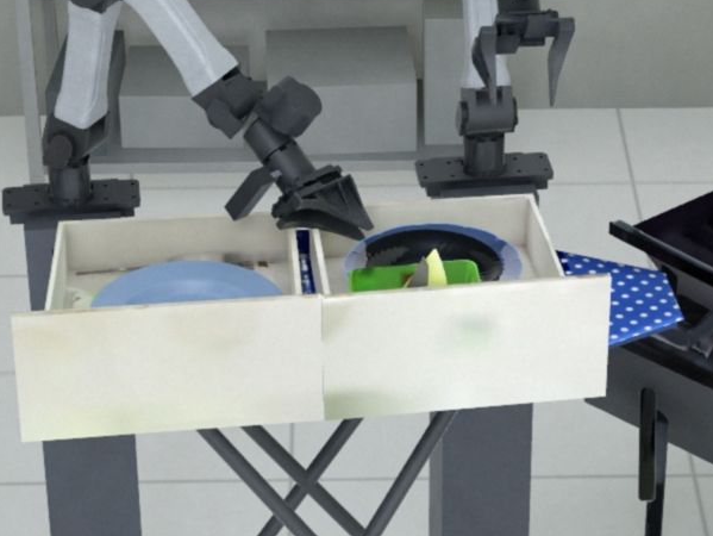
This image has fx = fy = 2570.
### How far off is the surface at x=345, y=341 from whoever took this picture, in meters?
The surface at x=345, y=341 sits about 3.19 m away.

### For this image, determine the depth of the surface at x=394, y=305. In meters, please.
Maybe 3.18 m.

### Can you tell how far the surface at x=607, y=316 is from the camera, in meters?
Close to 3.23 m.

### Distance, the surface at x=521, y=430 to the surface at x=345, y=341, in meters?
It comes to 0.83 m.

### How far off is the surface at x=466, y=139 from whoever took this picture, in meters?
Maybe 3.76 m.

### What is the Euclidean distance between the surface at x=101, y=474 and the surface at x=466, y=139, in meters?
Just about 0.76 m.

